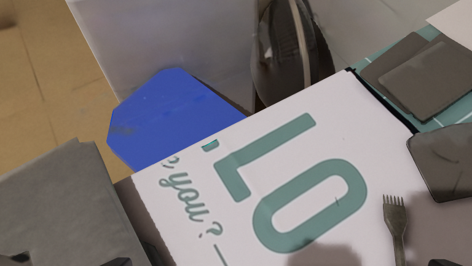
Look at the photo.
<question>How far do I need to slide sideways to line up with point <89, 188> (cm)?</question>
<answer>12.8 cm left</answer>
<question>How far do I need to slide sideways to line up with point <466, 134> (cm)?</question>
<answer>18.4 cm right</answer>
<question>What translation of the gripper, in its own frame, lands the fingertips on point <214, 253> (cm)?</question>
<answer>3.3 cm left / 6.8 cm down / 15.0 cm forward</answer>
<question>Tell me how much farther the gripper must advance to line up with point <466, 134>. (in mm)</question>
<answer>Around 214 mm</answer>
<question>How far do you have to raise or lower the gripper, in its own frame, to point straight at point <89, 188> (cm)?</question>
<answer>2.2 cm down</answer>
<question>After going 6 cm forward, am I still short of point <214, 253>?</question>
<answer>Yep</answer>
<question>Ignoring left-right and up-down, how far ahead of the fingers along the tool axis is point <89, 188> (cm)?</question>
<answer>Around 15.8 cm</answer>
